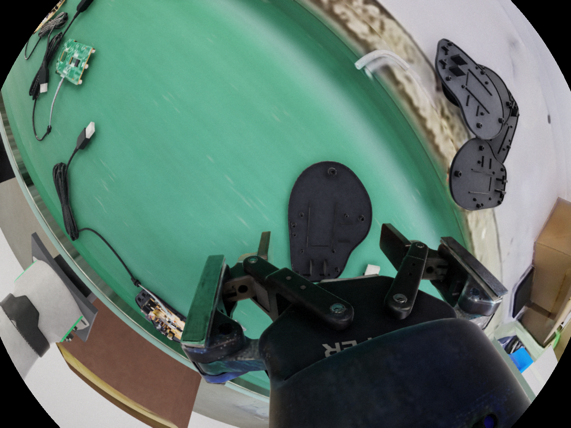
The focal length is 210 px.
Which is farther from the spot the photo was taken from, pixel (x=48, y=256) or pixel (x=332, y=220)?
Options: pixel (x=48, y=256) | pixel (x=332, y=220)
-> pixel (x=48, y=256)
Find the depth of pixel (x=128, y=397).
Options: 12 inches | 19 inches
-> 12 inches
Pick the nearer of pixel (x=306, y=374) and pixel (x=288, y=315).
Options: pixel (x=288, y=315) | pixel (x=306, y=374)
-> pixel (x=306, y=374)
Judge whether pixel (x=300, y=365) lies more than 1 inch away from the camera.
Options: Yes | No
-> Yes
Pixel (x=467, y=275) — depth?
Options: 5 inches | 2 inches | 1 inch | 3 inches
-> 3 inches
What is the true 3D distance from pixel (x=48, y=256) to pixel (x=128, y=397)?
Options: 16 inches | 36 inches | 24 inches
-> 16 inches
